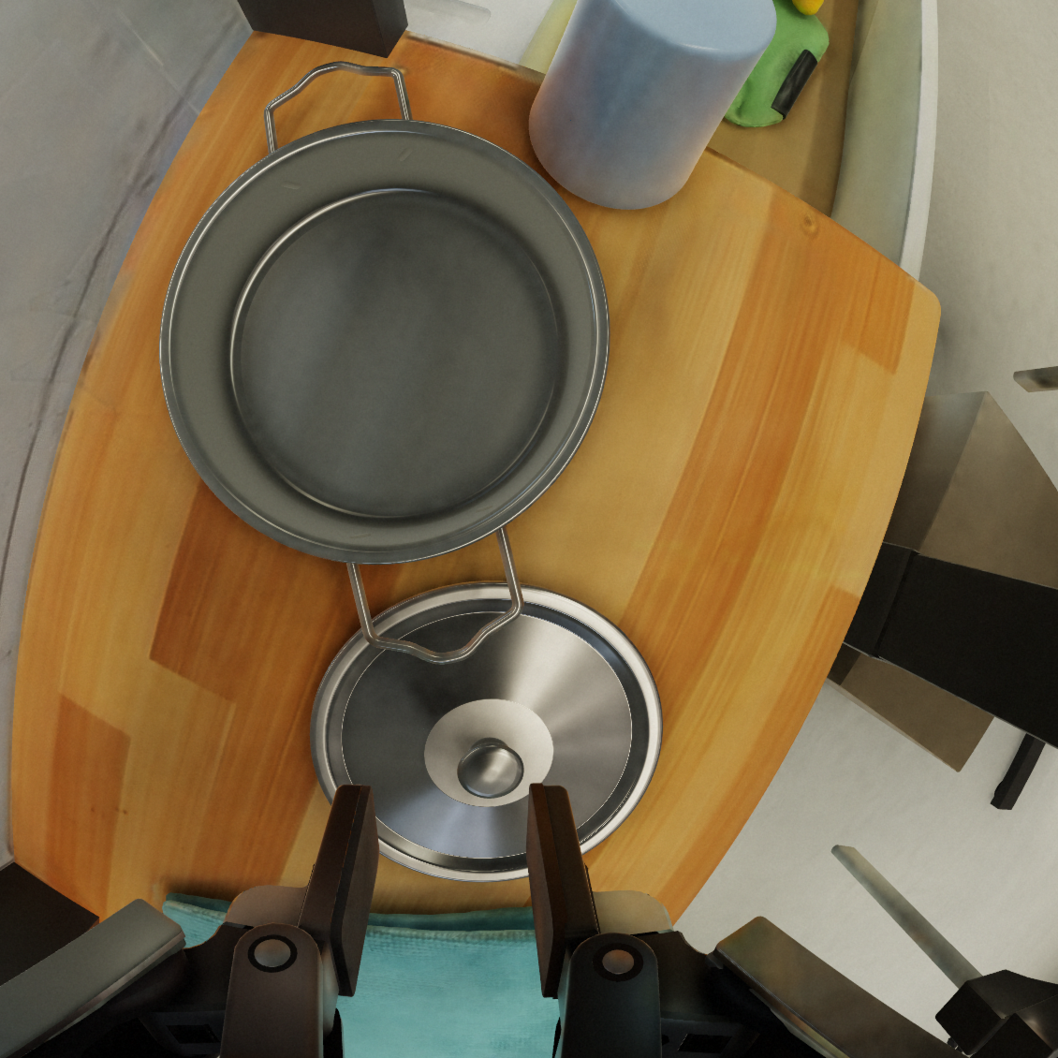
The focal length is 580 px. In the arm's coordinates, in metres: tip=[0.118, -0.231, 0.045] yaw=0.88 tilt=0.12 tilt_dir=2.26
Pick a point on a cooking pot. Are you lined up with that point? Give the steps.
Cooking pot: at (379, 265)
Where the gripper would land: (454, 728)
Offset right in the picture ≈ -0.020 m
Offset up in the picture ≈ 0.121 m
Picture right, in the arm's axes = (cos(yaw), sin(yaw)) = (cos(0.88), sin(0.88)) = (0.637, 0.771)
Picture up, in the arm's axes = (-sin(yaw), cos(yaw)) = (-0.771, 0.637)
Move = offset right × picture right + offset up × picture up = -0.020 × (0.637, 0.771) + 0.121 × (-0.771, 0.637) = (-0.106, 0.062) m
Target = tip + move = (0.118, -0.231) + (-0.106, 0.062) = (0.012, -0.169) m
Distance to move = √((-0.106)² + 0.062²) = 0.123 m
Lined up (within 0.02 m)? 0.123 ≥ 0.02, so no
